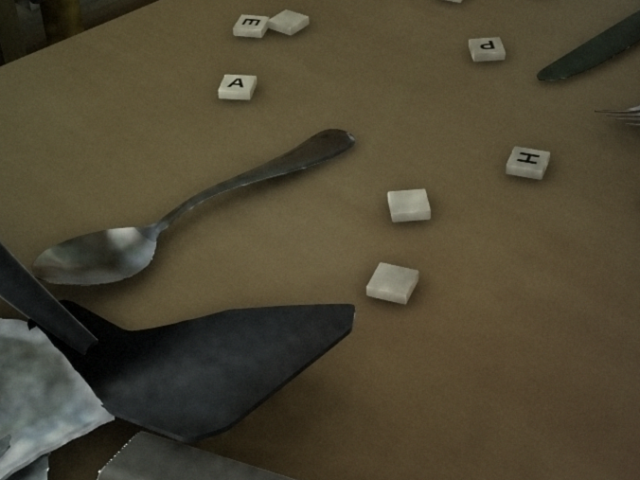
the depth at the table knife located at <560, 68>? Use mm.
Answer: 660 mm
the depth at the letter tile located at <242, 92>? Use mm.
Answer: 647 mm
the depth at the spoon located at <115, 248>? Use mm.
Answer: 542 mm
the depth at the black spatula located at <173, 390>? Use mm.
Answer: 430 mm
